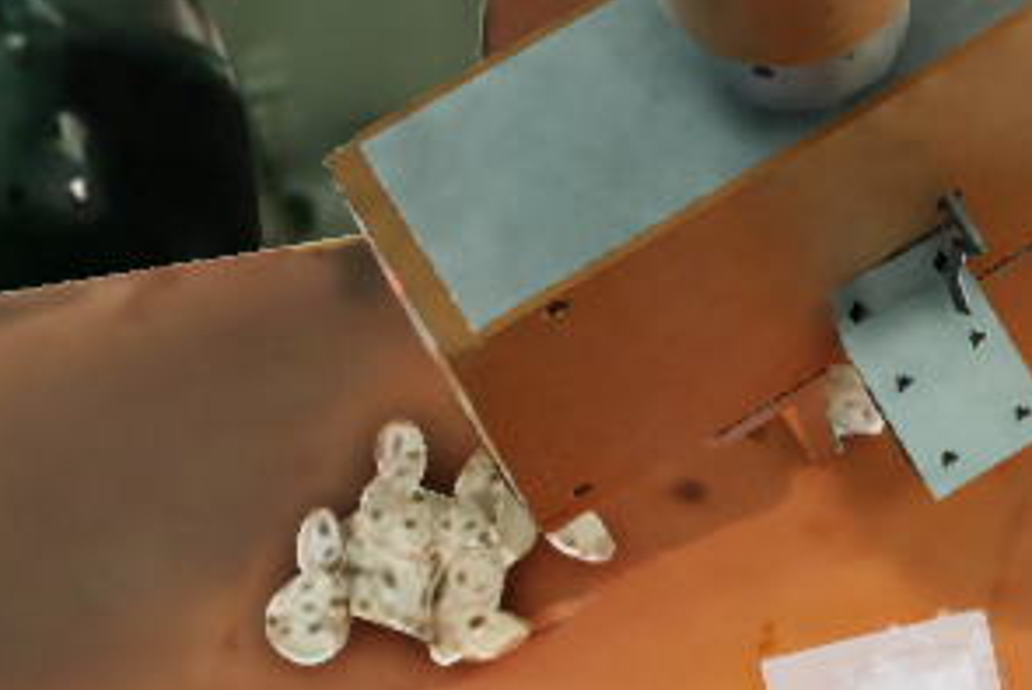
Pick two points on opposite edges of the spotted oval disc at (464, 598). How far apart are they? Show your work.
True size ≈ 2.8 cm
Edge pixels: (434, 659), (493, 541)
Size in the image = √((493 - 434)² + (659 - 541)²) = 132 px
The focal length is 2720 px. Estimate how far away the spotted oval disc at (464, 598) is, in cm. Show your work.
Depth = focal length × true size / size in the image = 2720 × 2.8 / 132 = 57.7 cm
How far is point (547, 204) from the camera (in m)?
0.433
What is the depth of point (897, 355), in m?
0.496
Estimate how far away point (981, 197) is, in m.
0.485
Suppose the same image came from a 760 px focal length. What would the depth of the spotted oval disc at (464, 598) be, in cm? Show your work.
Depth = focal length × true size / size in the image = 760 × 2.8 / 132 = 16.1 cm
